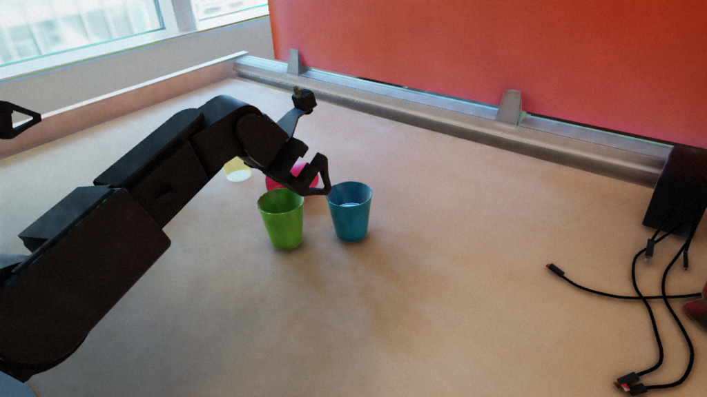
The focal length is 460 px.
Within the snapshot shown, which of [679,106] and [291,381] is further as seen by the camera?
[679,106]

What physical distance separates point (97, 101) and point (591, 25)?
122.9 centimetres

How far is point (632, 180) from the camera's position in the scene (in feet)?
3.01

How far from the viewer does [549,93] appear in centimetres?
97.2

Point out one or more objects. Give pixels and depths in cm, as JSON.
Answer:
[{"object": "green plastic cup", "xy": [286, 224], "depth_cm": 74.0}, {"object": "blue plastic cup", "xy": [349, 200], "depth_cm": 80.8}]

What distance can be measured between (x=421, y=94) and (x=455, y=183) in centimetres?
37.0

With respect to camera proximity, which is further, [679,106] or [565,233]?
[679,106]

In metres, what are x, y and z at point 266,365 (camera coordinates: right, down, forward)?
(-0.111, 0.215, 0.586)

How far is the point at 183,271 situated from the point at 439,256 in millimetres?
419

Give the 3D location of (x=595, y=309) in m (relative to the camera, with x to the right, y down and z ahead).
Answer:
(0.337, 0.154, 0.636)

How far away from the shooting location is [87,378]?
0.58 meters

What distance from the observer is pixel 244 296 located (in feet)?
2.27

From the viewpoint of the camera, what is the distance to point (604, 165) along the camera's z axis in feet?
3.08

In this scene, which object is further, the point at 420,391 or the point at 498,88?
the point at 498,88

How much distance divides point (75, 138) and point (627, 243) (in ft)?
4.25

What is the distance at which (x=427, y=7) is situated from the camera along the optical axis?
1.06 metres

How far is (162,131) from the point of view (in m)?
0.54

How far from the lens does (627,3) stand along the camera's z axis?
0.81m
